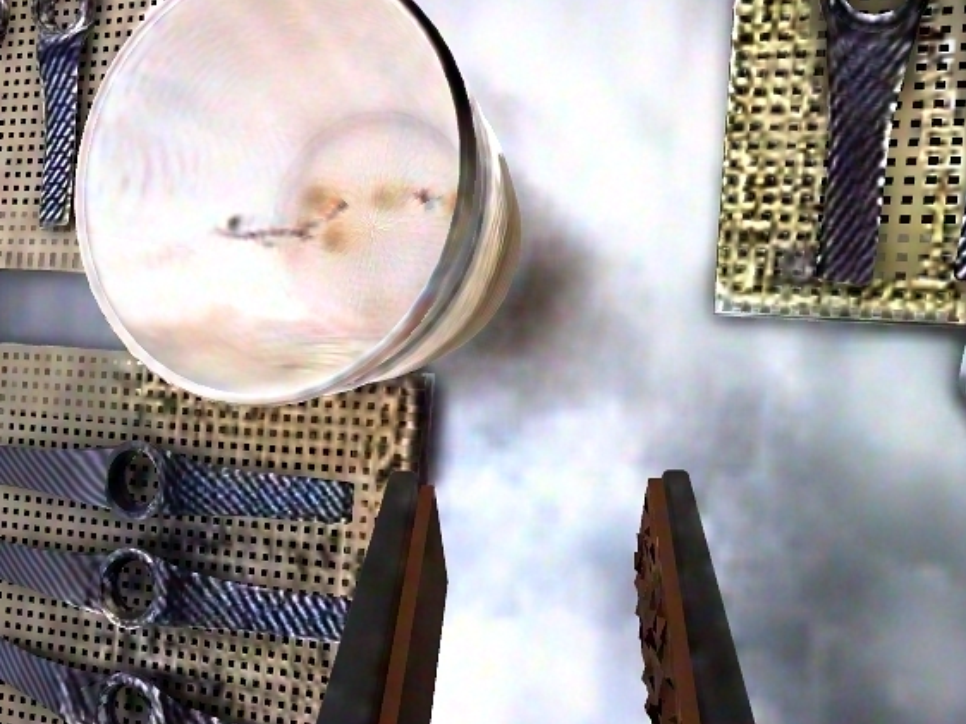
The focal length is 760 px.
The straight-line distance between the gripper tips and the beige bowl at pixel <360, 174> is 0.233 m.
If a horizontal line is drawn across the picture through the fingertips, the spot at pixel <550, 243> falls above it.
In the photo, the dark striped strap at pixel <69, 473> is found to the left of the gripper.
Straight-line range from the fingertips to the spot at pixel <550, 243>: 0.217 m.
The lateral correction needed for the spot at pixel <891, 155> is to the right.
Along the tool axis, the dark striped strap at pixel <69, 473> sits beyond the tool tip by 0.172 m.
